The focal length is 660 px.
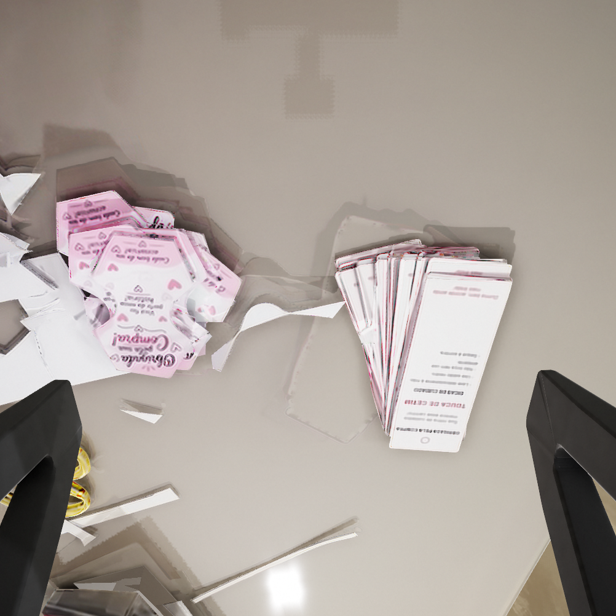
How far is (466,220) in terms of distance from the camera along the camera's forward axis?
0.316 m

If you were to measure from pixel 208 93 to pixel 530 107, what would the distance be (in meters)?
0.139

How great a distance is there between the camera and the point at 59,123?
290 mm

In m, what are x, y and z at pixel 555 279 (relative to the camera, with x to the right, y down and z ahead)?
(0.126, -0.015, 0.335)

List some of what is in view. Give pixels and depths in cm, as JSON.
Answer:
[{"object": "crossed white paper strips", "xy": [110, 513], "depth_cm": 44.1}, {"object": "care card", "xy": [458, 336], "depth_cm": 34.4}, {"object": "thin white paper strip", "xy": [217, 589], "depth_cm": 49.0}, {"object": "pink tag", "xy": [152, 292], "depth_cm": 32.3}]

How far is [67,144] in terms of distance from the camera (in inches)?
11.64

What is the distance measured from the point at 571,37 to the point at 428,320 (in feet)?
0.470

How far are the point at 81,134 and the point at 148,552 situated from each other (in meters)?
0.305

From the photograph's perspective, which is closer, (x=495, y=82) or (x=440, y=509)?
(x=495, y=82)

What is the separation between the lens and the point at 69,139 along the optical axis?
0.966 feet

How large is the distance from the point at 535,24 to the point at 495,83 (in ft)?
0.086

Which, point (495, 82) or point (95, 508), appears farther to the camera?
point (95, 508)

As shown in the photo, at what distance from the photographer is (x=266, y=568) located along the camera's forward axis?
475mm

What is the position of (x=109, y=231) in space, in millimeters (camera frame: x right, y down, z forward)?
(-92, -35, 305)

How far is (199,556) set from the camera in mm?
470

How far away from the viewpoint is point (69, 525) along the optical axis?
0.448m

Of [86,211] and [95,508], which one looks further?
[95,508]

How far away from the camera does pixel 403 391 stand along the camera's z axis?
36.7cm
